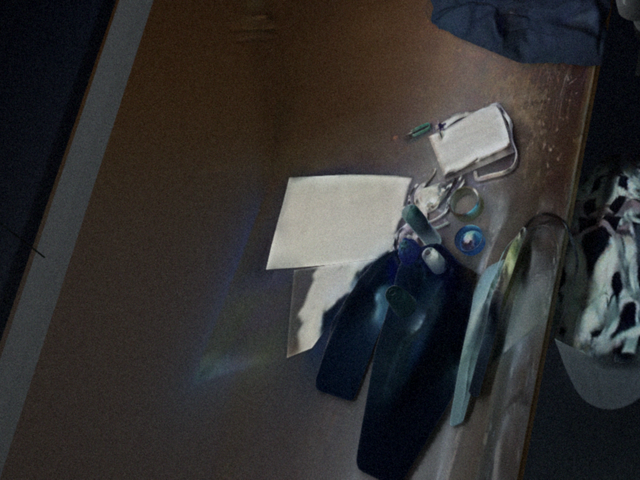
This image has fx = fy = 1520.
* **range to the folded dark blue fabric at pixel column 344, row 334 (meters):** 4.28
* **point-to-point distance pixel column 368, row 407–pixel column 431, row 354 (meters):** 0.23
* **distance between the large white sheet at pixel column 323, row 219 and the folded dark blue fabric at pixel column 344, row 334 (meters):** 0.45
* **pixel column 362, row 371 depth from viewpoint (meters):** 4.26
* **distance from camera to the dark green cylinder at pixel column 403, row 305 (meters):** 4.19
